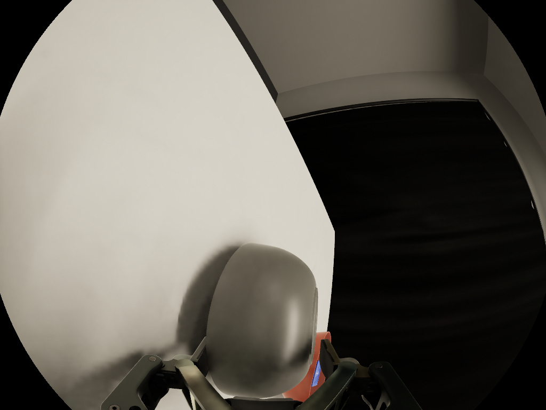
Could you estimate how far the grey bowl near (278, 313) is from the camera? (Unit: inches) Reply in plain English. From the lens, the grey bowl near (278, 313) is about 4.8 inches away.
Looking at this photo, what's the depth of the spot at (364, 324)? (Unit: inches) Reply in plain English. The distance from the camera to the spot at (364, 324) is 28.6 inches.
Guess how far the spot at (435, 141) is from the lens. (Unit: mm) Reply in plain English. From where the picture was taken, the spot at (435, 141) is about 971 millimetres away.
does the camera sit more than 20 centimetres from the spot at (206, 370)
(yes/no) No.
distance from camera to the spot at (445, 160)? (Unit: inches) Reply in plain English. The spot at (445, 160) lies at roughly 34.5 inches from the camera.
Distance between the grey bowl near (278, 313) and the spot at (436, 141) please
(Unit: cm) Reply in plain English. The grey bowl near (278, 313) and the spot at (436, 141) are 147.8 centimetres apart.
